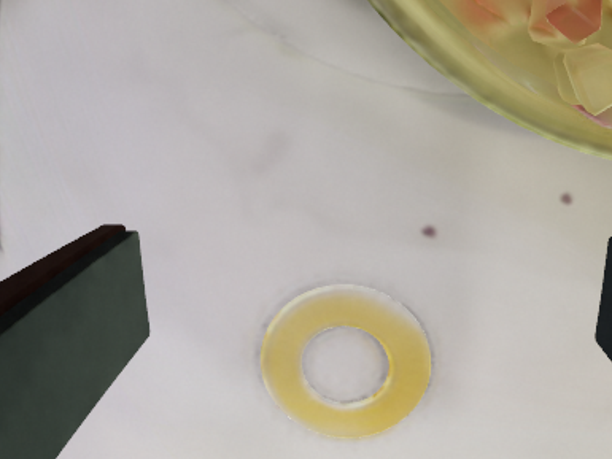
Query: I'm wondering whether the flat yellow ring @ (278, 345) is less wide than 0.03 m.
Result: no
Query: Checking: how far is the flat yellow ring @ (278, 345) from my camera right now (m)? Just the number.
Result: 0.238
